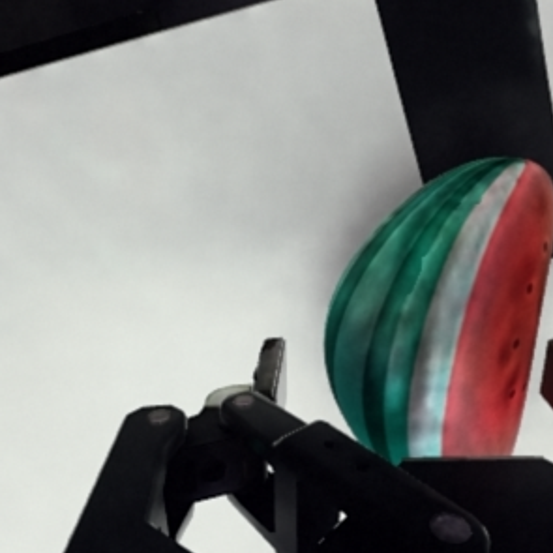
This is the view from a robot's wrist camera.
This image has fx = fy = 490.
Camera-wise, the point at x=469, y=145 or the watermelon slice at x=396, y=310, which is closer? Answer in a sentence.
That's the watermelon slice at x=396, y=310.
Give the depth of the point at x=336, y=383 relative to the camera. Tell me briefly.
Estimated at 15.4 centimetres.
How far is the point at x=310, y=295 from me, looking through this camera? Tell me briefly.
Close to 19.3 centimetres.
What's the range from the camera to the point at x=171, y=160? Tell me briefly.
Around 18.5 centimetres.
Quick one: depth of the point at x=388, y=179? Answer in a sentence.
I'd say 17.7 centimetres.
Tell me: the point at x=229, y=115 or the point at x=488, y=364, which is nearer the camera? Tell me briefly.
the point at x=488, y=364
